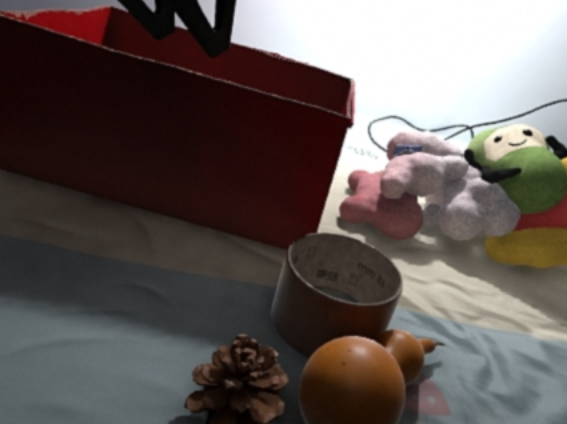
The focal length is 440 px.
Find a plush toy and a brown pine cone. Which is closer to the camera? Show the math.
Plush toy: pixel (446, 198), depth ≈ 45.2 cm
Brown pine cone: pixel (255, 396), depth ≈ 21.6 cm
Compare the depths: 21.6 < 45.2
Closer: brown pine cone
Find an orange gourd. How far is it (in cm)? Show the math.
Location: (332, 390)
Opposite edges: (315, 352), (404, 405)
Apparent size = √((404 - 315)² + (405 - 352)²) = 104 px
Real size ≈ 4.9 cm
Distance = focal length · real size / apparent size = 440 · 4.9 / 104 = 20.7 cm
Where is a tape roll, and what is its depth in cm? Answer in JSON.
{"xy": [311, 259], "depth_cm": 32.2}
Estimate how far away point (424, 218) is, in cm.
48.2
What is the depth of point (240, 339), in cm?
22.7
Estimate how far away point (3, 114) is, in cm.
34.6
